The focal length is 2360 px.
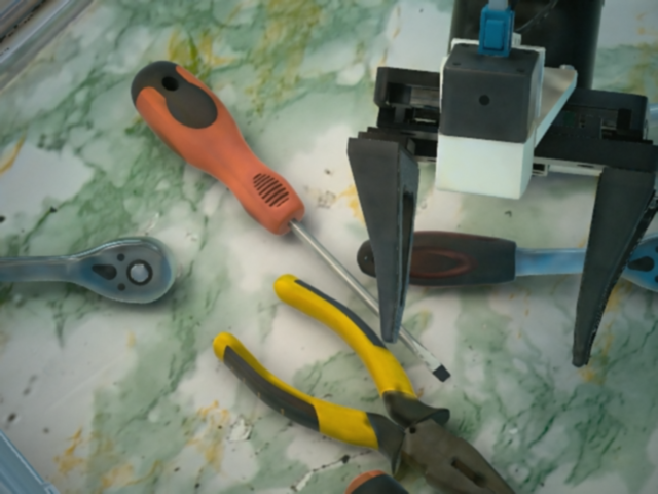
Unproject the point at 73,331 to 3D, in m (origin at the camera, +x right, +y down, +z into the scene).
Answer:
(-0.110, 0.036, 1.013)

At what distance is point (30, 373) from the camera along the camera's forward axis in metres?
1.002

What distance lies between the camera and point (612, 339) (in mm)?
1003

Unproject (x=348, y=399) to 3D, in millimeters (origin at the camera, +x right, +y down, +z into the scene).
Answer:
(8, 64, 991)

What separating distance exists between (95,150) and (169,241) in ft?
0.200

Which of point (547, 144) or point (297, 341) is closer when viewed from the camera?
point (547, 144)

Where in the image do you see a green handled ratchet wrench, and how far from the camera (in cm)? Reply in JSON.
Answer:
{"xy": [141, 280], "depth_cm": 100.6}

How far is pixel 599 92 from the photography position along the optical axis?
87.2 cm

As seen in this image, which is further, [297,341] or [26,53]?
[26,53]

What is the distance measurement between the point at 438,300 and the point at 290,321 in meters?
0.064

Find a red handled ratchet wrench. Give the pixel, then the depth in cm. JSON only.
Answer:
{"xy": [495, 266], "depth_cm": 100.3}

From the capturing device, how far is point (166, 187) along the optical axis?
1.053 m

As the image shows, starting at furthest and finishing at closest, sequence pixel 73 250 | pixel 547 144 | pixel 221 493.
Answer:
pixel 73 250, pixel 221 493, pixel 547 144

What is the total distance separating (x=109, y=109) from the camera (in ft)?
3.538

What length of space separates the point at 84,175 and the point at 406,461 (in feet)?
0.675

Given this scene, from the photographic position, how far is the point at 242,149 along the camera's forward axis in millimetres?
1037

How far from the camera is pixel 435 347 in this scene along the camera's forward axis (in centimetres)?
100.4

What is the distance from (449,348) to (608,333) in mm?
68

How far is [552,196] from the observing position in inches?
41.14
